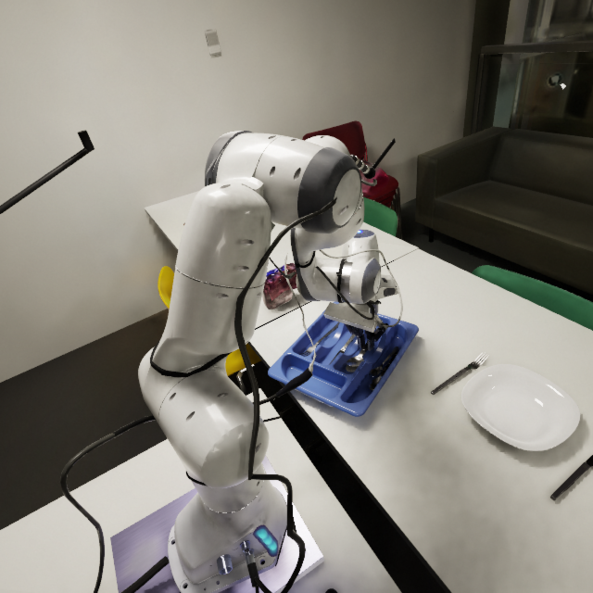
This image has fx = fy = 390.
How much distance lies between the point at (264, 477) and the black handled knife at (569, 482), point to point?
62.9 cm
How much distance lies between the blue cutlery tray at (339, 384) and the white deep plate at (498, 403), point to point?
36.8 cm
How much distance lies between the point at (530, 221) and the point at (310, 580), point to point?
215.5 cm
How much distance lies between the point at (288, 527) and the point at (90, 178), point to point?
219.3 cm
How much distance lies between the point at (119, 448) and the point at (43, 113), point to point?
167.9 cm
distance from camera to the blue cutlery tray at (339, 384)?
99.1 cm
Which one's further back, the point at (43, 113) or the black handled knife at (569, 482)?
the point at (43, 113)
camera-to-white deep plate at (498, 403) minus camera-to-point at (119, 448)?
-95.0 cm
